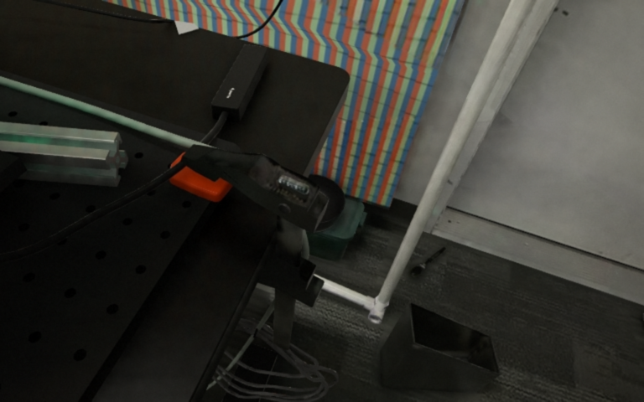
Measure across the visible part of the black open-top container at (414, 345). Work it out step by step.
Actual span ≈ 26.9 cm
Opposite edges: (385, 343), (495, 351)
Span in the image = √((495 − 385)² + (351 − 343)²) = 110 px
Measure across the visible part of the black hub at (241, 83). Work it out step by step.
Actual span ≈ 2.6 cm
Opposite edges: (226, 76), (254, 90)
Span in the image = √((254 − 226)² + (90 − 76)²) = 31 px
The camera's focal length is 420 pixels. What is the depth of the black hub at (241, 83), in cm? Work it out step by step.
Depth = focal length × actual span / span in the image = 420 × 2.6 / 31 = 35.2 cm
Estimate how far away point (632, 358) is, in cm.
121.4
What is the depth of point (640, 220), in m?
1.272
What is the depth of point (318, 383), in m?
1.074
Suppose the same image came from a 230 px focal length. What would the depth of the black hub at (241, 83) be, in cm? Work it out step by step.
Depth = focal length × actual span / span in the image = 230 × 2.6 / 31 = 19.3 cm
